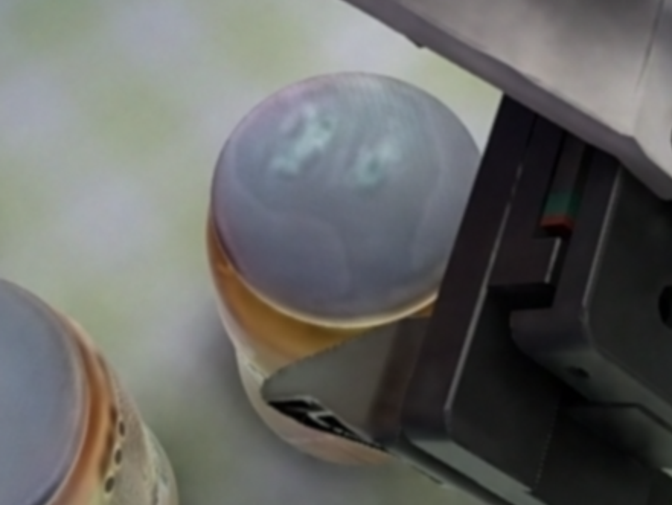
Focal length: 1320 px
Q: Is pixel (619, 237) set back farther from the camera than pixel (180, 57)? Write 1 for yes and 0 for no.
A: 0
Q: Is pixel (480, 342) set back farther from the camera than pixel (3, 145)? Write 1 for yes and 0 for no.
A: 0
Q: Is pixel (325, 247) set back farther from the camera than pixel (401, 484)? Write 1 for yes and 0 for no.
A: 0
Q: Let me know the depth of pixel (596, 337).
A: 16.5 centimetres.
